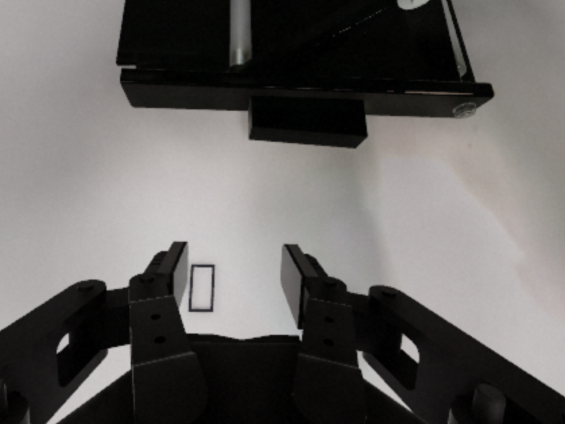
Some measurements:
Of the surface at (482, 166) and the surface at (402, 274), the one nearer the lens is the surface at (402, 274).
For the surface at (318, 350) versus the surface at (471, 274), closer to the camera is the surface at (318, 350).
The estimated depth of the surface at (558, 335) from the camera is 33.7 centimeters.
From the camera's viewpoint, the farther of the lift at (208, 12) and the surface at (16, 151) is the lift at (208, 12).
